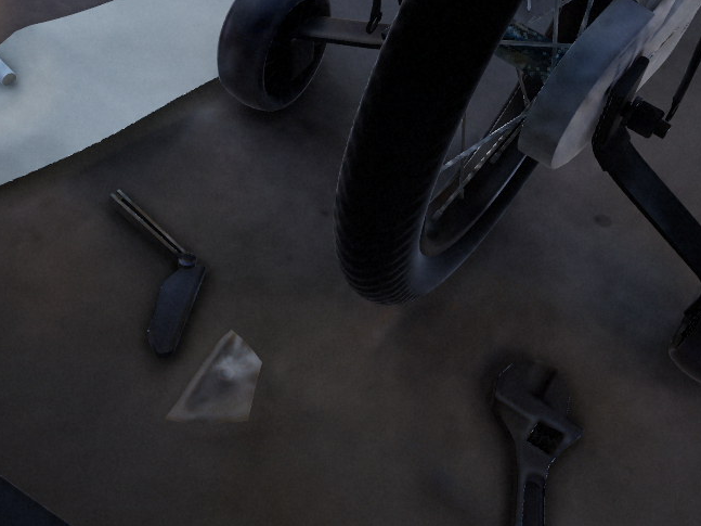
The small plastic bag seen at <233, 383> vs the point at <330, 221>: is the first one farther from the camera?
Answer: no
which is nearer, the white bicycle seen at <563, 66> or the adjustable wrench seen at <543, 410>
Answer: white bicycle
how far away is the point at <326, 428> from the camera in this shot
Report lengths in inches. Digits only.
Answer: 21.5
Does the camera see the point at <609, 390> from a shorter distance than the point at <383, 18>?
Answer: yes
How far into the scene is the point at <35, 474>, counting from the camera in inches? Digits only.
Answer: 19.7
